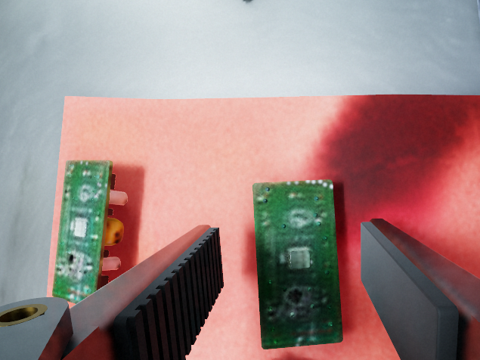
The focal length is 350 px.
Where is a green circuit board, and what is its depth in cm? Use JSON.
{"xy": [289, 231], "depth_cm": 12.2}
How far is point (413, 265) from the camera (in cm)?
7.1
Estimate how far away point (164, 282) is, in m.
0.067
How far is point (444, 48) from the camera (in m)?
0.131
